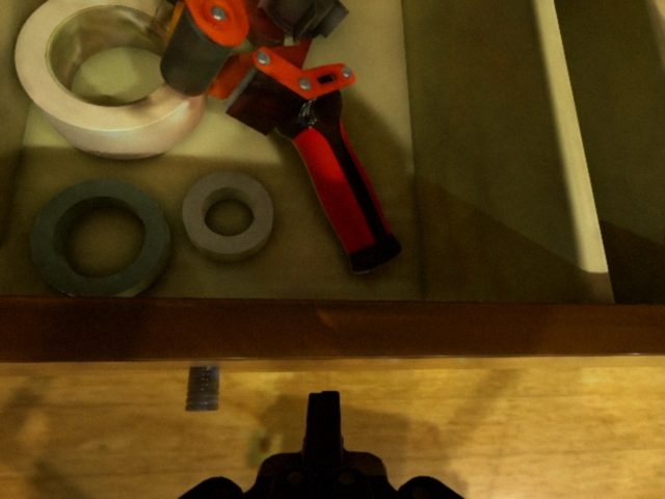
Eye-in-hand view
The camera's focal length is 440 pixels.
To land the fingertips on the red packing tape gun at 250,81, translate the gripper 4.5 centimetres left, 13.3 centimetres up and 13.4 centimetres forward.
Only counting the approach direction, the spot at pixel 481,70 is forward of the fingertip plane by 12.0 centimetres.
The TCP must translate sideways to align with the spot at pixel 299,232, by 2.0 centimetres left.
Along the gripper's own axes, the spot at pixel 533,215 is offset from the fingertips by 9.2 centimetres right, 6.7 centimetres up and 5.2 centimetres forward.
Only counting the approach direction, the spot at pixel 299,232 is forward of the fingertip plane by 16.3 centimetres.
